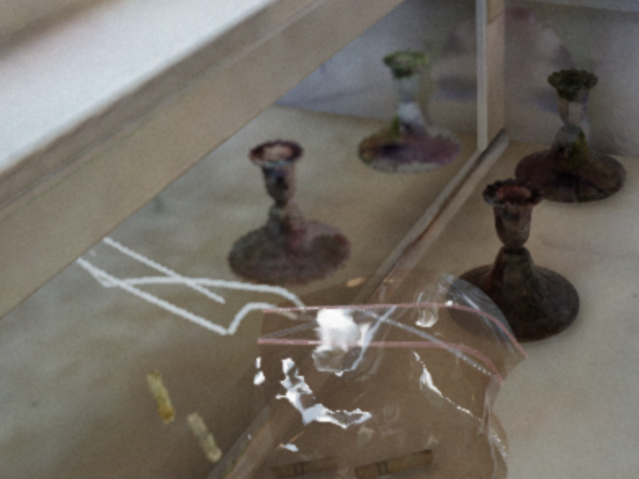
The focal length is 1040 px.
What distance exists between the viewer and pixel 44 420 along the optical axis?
45.4 centimetres

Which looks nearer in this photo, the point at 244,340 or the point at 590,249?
the point at 244,340

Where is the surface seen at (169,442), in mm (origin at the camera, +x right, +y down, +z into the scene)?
(-77, 105, 544)

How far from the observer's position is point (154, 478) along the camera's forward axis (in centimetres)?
53.8

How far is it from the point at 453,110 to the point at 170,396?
38.5 centimetres

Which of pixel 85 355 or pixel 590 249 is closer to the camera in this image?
pixel 85 355

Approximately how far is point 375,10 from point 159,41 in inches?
9.59

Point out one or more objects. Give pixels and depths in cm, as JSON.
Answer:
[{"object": "dark candlestick holder", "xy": [533, 311], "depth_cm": 70.7}, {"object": "clear plastic bag", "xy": [361, 353], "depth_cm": 54.2}]

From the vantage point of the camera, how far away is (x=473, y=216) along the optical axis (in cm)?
84.5

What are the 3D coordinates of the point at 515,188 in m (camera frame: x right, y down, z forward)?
(0.133, -0.034, 0.701)

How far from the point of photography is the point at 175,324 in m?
0.529

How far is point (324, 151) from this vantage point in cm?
63.8

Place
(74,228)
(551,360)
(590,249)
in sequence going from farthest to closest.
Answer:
1. (590,249)
2. (551,360)
3. (74,228)

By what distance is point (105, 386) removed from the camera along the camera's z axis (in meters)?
0.487

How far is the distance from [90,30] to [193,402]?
210mm

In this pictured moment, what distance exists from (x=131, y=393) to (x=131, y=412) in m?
0.010

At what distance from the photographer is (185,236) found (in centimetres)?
52.2

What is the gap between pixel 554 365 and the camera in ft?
2.219
